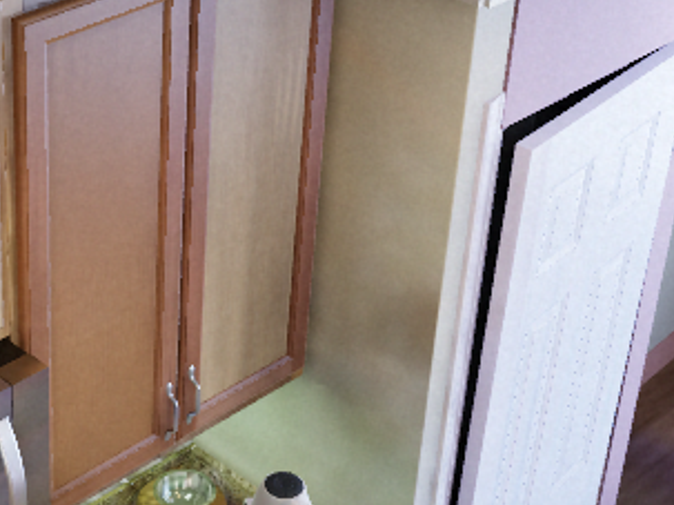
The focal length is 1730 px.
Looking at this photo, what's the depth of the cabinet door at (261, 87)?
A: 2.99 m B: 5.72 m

A

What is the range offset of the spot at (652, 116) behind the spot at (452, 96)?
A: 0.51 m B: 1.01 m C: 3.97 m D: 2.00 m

A

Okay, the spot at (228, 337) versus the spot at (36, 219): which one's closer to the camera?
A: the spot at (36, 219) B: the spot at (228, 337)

A

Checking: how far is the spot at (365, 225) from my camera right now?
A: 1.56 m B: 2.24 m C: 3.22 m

C

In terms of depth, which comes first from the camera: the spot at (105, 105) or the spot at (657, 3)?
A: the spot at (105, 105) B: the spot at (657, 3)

A

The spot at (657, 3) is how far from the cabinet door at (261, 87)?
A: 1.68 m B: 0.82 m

B

